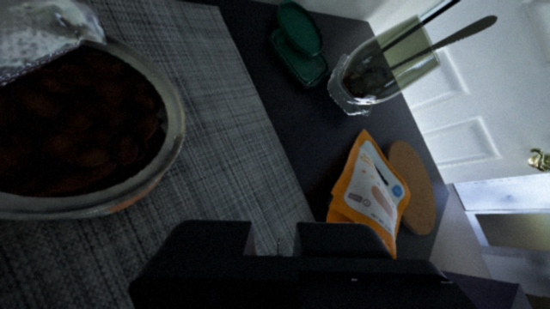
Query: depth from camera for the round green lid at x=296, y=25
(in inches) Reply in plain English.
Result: It's 11.1 in away.
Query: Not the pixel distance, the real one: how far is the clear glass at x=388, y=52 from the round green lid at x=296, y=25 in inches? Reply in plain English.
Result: That's roughly 5.3 in.
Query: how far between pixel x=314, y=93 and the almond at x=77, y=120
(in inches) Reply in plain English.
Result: Approximately 10.0 in.
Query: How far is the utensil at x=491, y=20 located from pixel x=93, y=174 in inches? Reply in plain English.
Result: About 15.9 in apart.
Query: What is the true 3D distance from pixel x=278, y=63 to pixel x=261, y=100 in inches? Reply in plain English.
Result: Estimated: 2.8 in.
